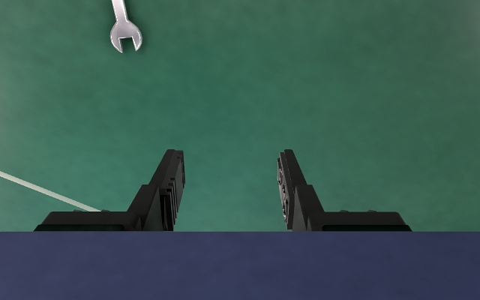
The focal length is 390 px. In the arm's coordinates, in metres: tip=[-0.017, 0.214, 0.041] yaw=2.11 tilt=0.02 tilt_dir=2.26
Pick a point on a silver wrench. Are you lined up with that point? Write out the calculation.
Silver wrench: pixel (129, 30)
Where the gripper would land: (230, 113)
Error right in the image ≈ -0.054 m
Error up in the image ≈ 0.048 m
Image right, in the arm's axes = (cos(yaw), sin(yaw)) = (cos(2.11), sin(2.11)) = (-0.513, 0.858)
Image up, in the arm's axes = (-sin(yaw), cos(yaw)) = (-0.858, -0.513)
Move = error right × image right + error up × image up = -0.054 × (-0.513, 0.858) + 0.048 × (-0.858, -0.513) = (-0.013, -0.071) m
New position = tip + move = (-0.017, 0.214) + (-0.013, -0.071) = (-0.030, 0.143) m
Distance to move = √((-0.013)² + (-0.071)²) = 0.072 m
Lined up (within 0.02 m)? 0.072 ≥ 0.02, so no
